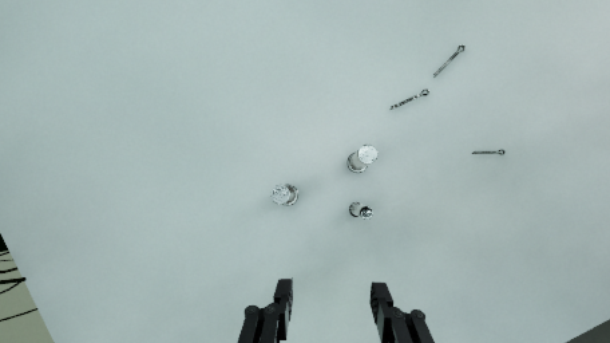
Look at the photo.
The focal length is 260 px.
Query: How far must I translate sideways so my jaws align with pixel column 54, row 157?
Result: 339 mm left.
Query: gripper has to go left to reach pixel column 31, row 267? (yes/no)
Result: Yes.
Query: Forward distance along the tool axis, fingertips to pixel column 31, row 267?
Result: Roughly 129 mm.
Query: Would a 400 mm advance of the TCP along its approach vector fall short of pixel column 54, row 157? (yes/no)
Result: No.
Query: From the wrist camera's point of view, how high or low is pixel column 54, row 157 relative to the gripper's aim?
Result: 50 mm up.
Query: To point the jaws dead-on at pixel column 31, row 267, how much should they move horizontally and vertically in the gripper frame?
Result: 365 mm left / 79 mm down.
